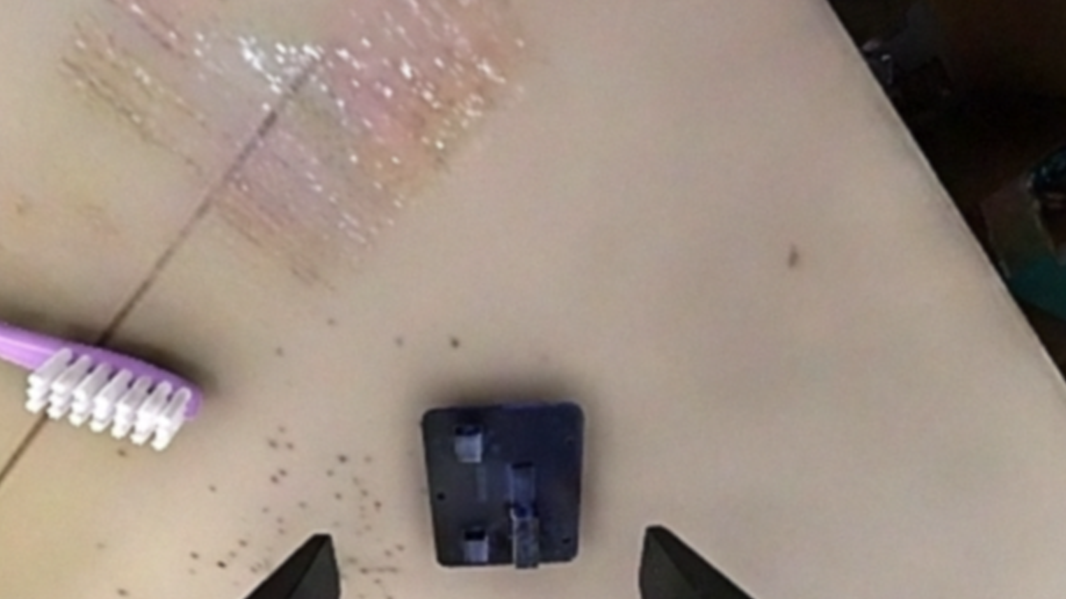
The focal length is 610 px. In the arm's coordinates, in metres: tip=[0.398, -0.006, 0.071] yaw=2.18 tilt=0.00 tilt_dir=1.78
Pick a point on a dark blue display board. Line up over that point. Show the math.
Dark blue display board: at (516, 507)
Spot straight below the gripper: (485, 471)
Offset right in the picture ≈ 0.007 m
Offset up in the picture ≈ -0.010 m
Picture right, in the arm's axes = (cos(yaw), sin(yaw)) = (cos(2.18), sin(2.18)) = (-0.572, 0.820)
Picture up, in the arm's axes = (-sin(yaw), cos(yaw)) = (-0.820, -0.572)
Move = offset right × picture right + offset up × picture up = 0.007 × (-0.572, 0.820) + (-0.010) × (-0.820, -0.572) = (0.004, 0.011) m
New position = tip + move = (0.398, -0.006) + (0.004, 0.011) = (0.402, 0.005) m
Distance to move = √(0.004² + 0.011²) = 0.012 m
Already lined up (within 0.02 m)? 0.012 < 0.02, so yes
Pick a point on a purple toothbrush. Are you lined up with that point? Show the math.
Purple toothbrush: at (98, 395)
Spot straight below the gripper: (485, 471)
Offset right in the picture ≈ -0.067 m
Offset up in the picture ≈ 0.028 m
Picture right, in the arm's axes = (cos(yaw), sin(yaw)) = (cos(2.18), sin(2.18)) = (-0.572, 0.820)
Picture up, in the arm's axes = (-sin(yaw), cos(yaw)) = (-0.820, -0.572)
Move = offset right × picture right + offset up × picture up = -0.067 × (-0.572, 0.820) + 0.028 × (-0.820, -0.572) = (0.015, -0.071) m
New position = tip + move = (0.398, -0.006) + (0.015, -0.071) = (0.413, -0.077) m
Distance to move = √(0.015² + (-0.071)²) = 0.073 m
Lined up (within 0.02 m)? 0.073 ≥ 0.02, so no
